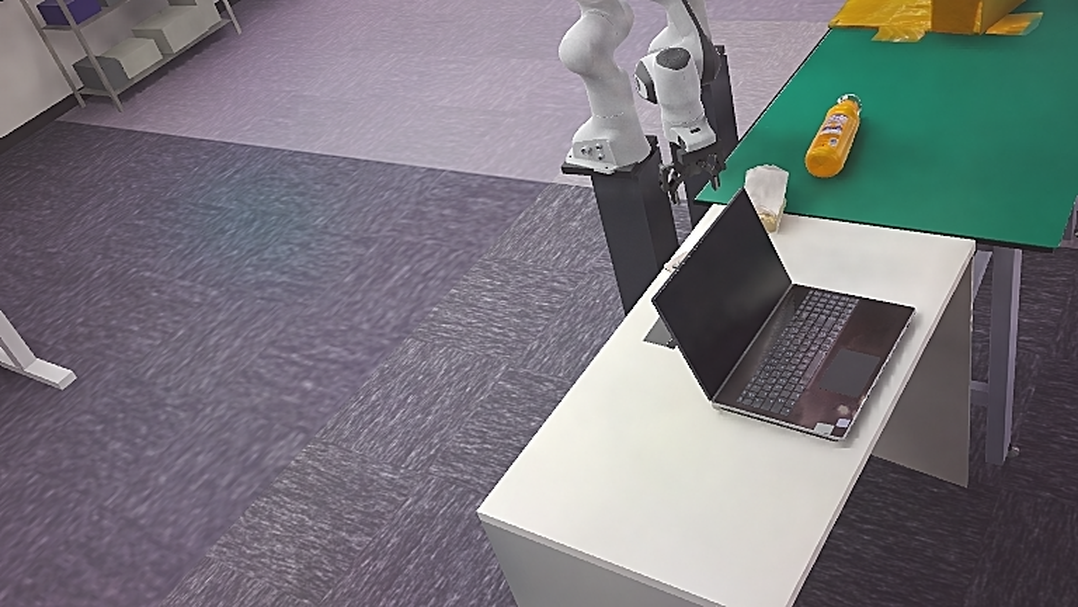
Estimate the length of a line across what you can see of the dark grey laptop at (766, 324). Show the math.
Physical size ≈ 41.5 cm
Edges: (679, 263), (868, 396)
Size in the image = √((868 − 679)² + (396 − 263)²) = 231 px
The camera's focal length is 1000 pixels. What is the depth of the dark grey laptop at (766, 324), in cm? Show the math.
Distance = focal length × physical size / size in the image = 1000 × 41.5 / 231 = 179.7 cm
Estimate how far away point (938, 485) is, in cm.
253.0
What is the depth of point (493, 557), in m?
2.700
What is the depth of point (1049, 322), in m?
2.865
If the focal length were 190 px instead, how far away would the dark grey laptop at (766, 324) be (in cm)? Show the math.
Distance = focal length × physical size / size in the image = 190 × 41.5 / 231 = 34.1 cm
